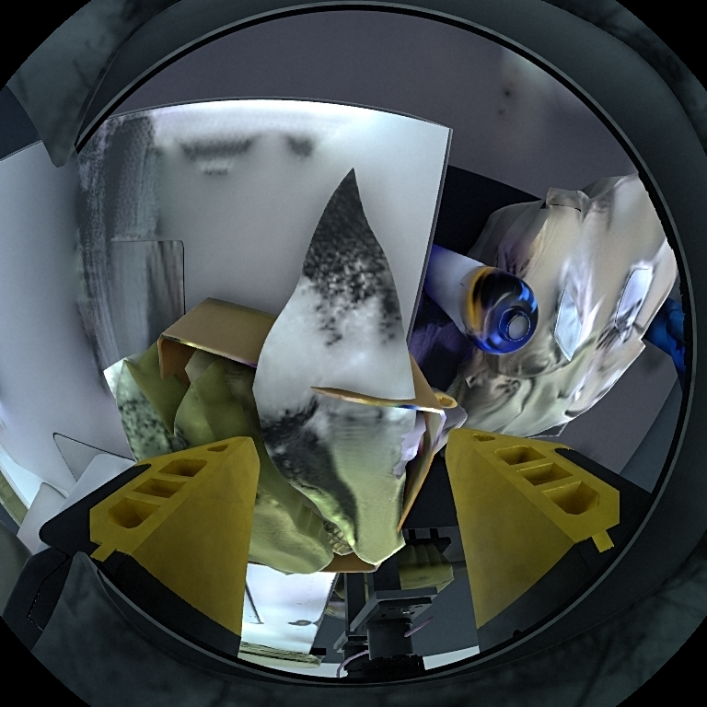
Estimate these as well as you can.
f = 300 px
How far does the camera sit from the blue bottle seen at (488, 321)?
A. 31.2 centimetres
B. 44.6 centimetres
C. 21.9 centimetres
C

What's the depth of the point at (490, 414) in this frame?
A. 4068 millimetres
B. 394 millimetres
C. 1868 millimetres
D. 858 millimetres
B

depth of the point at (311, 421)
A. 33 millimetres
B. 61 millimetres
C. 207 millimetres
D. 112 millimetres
D

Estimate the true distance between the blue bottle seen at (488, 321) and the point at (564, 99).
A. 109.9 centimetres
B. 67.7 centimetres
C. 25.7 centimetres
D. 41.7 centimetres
A

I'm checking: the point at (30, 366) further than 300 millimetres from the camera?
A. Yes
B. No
B

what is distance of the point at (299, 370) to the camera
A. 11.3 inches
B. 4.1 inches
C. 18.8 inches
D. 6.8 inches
B

